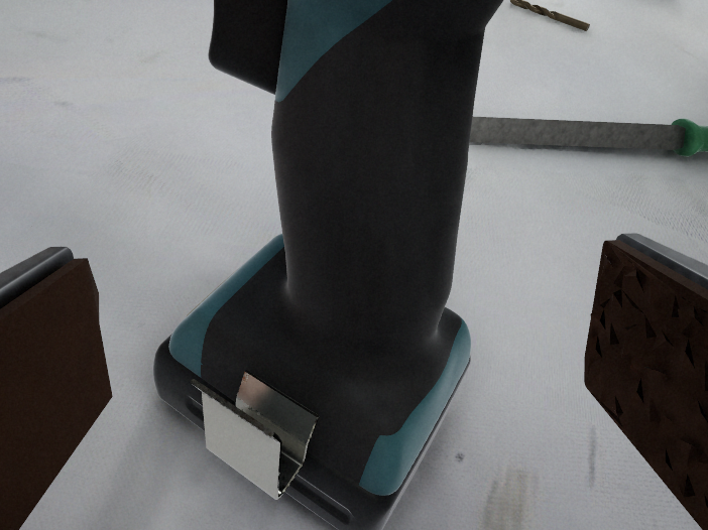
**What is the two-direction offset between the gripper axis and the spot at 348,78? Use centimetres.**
Right by 0.1 cm, then up by 3.7 cm.

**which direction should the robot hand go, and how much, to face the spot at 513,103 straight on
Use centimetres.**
Right by 11.8 cm, then up by 2.2 cm.

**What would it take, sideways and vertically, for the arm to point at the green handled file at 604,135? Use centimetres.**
Right by 15.9 cm, then up by 0.5 cm.

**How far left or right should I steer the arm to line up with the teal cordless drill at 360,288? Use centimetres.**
Right by 0.4 cm.

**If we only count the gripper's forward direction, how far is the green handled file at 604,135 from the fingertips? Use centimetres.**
25.6 cm.

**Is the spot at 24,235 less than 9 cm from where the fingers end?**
Nope.

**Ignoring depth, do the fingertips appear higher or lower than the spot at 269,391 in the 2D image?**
Higher.

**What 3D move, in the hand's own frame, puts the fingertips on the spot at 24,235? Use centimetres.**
Left by 13.4 cm, then down by 2.6 cm, then forward by 15.0 cm.

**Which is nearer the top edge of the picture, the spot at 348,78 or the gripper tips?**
The spot at 348,78.

